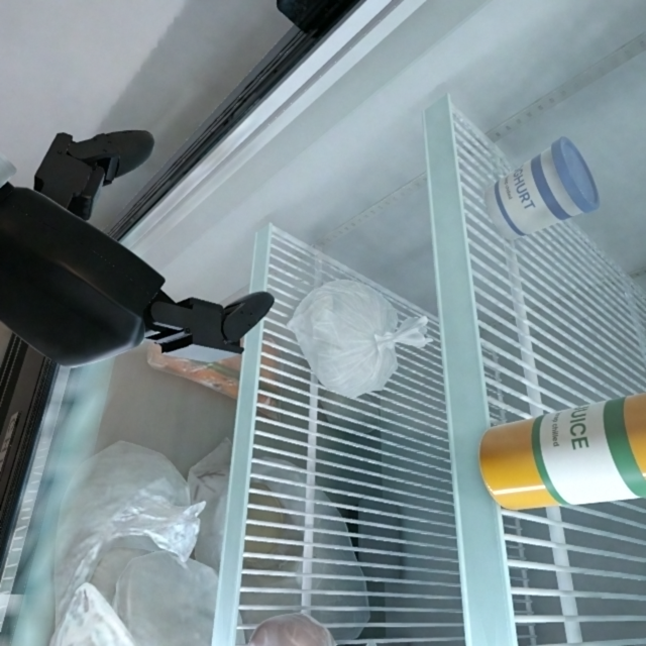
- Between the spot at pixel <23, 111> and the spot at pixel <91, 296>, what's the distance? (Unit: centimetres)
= 84.6
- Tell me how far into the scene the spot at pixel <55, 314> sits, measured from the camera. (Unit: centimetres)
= 24.1
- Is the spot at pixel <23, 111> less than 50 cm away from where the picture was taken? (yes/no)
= No
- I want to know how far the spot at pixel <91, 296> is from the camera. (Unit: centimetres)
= 23.1
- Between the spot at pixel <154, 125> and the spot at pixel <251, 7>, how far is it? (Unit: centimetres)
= 28.0
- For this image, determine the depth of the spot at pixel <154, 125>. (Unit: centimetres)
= 90.7
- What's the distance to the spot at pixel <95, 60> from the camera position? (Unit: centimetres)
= 80.2
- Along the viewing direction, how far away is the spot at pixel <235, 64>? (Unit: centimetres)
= 79.8
